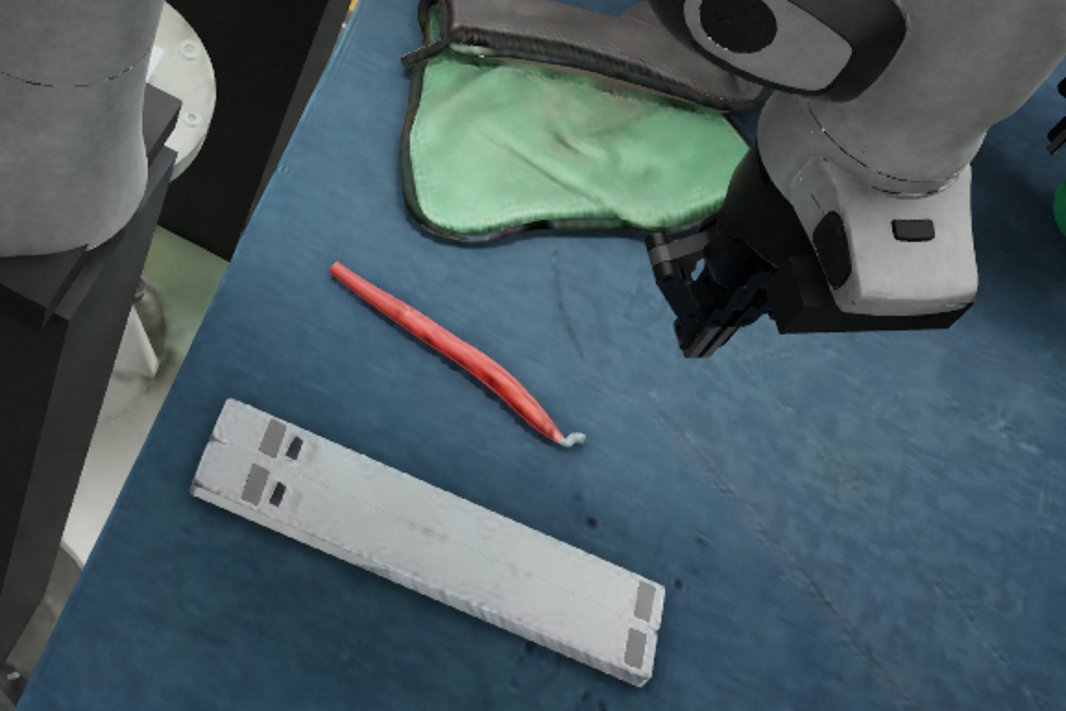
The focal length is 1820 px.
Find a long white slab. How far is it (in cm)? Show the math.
Pixel: (542, 567)
Edge pixels: (207, 444), (656, 638)
Size in pixels = sqrt((656 - 207)**2 + (638 - 444)**2) = 489 px
Real size ~ 27.4 cm
Depth = focal length * real size / size in pixels = 1820 * 27.4 / 489 = 102.0 cm
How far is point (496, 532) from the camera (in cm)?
103.0
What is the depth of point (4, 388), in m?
1.119
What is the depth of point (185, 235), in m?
1.814
